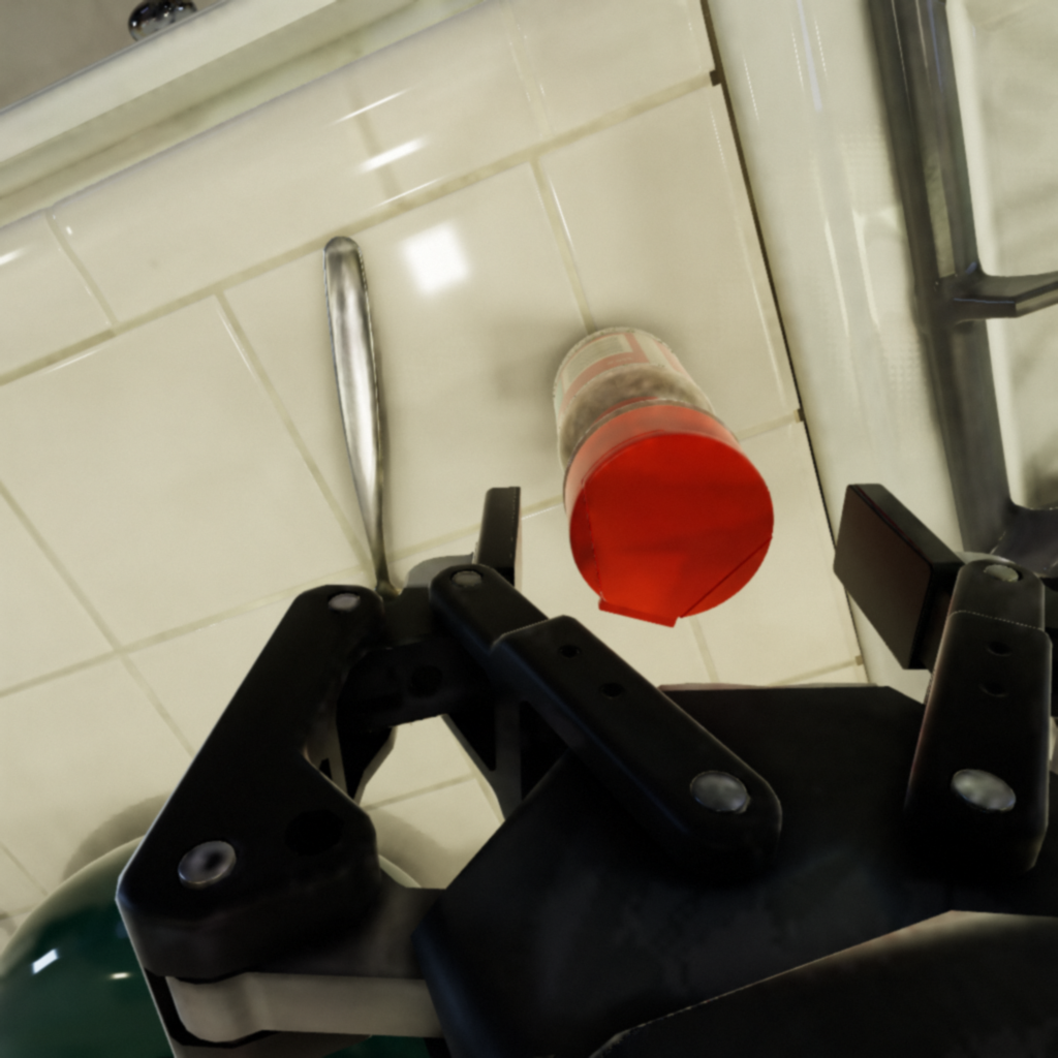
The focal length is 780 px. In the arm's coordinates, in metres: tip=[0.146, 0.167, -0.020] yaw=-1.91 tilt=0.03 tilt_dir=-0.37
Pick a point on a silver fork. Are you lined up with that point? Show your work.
Silver fork: at (365, 389)
Where the gripper would land: (651, 455)
Gap right in the picture: about -0.088 m
Gap up in the picture: about 0.003 m
Picture right, in the arm's axes = (cos(yaw), sin(yaw)) = (cos(-1.91), sin(-1.91)) = (-0.333, -0.943)
Picture up, in the arm's axes = (-sin(yaw), cos(yaw)) = (0.943, -0.333)
Move = gap right * picture right + gap up * picture up = -0.088 * (-0.333, -0.943) + 0.003 * (0.943, -0.333) = (0.032, 0.082) m
New position = tip + move = (0.146, 0.167) + (0.032, 0.082) = (0.178, 0.249) m
Distance to move = sqrt(0.032^2 + 0.082^2) = 0.088 m
Lined up (within 0.02 m)? 0.088 >= 0.02, so no
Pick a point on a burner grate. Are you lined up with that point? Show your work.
Burner grate: at (925, 73)
Where the gripper would land: (651, 455)
Gap right in the picture: about 0.083 m
Gap up in the picture: about 0.094 m
Picture right, in the arm's axes = (cos(yaw), sin(yaw)) = (cos(-1.91), sin(-1.91)) = (-0.333, -0.943)
Picture up, in the arm's axes = (-sin(yaw), cos(yaw)) = (0.943, -0.333)
Move = gap right * picture right + gap up * picture up = 0.083 * (-0.333, -0.943) + 0.094 * (0.943, -0.333) = (0.061, -0.110) m
New position = tip + move = (0.146, 0.167) + (0.061, -0.110) = (0.207, 0.057) m
Distance to move = sqrt(0.061^2 + (-0.110)^2) = 0.126 m
Lined up (within 0.02 m)? 0.126 >= 0.02, so no
